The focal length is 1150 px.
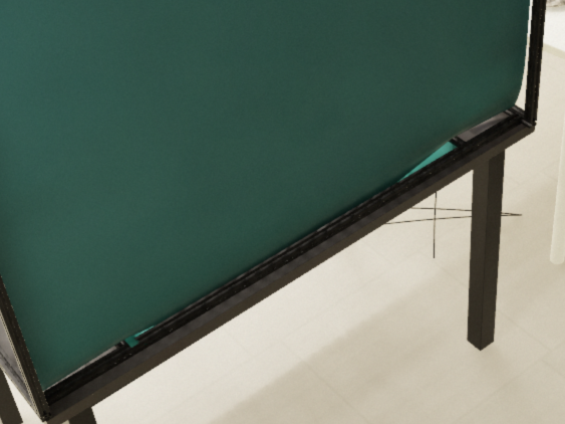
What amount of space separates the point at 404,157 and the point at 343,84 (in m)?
0.30

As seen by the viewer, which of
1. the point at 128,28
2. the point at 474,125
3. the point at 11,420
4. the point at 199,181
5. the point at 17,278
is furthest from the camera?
the point at 11,420

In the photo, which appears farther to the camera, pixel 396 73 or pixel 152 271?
pixel 396 73

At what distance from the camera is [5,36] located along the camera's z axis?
5.174ft

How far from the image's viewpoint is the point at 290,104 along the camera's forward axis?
2.01m

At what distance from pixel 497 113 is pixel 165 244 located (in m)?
0.87

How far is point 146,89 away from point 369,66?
491 millimetres

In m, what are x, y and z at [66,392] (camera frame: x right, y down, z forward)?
(-0.386, 0.323, 2.043)

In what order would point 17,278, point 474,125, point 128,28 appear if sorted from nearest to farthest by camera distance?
point 128,28, point 17,278, point 474,125

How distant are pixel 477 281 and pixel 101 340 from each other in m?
1.12

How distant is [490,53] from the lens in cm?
230.7

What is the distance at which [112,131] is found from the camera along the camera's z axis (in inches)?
70.34

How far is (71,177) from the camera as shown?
1782 mm

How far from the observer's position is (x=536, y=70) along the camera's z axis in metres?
2.38

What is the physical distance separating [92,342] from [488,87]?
0.96 meters

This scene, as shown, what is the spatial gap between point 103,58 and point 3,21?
7.27 inches

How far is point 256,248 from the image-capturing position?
217.0 centimetres

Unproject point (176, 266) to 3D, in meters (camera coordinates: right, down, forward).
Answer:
(-0.190, 0.098, 2.045)

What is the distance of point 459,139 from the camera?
2.44m

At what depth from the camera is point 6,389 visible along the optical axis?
282.5 cm

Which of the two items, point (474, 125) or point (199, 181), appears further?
point (474, 125)

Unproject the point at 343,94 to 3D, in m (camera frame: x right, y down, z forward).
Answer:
(0.111, -0.213, 2.091)

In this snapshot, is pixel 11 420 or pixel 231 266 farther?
pixel 11 420
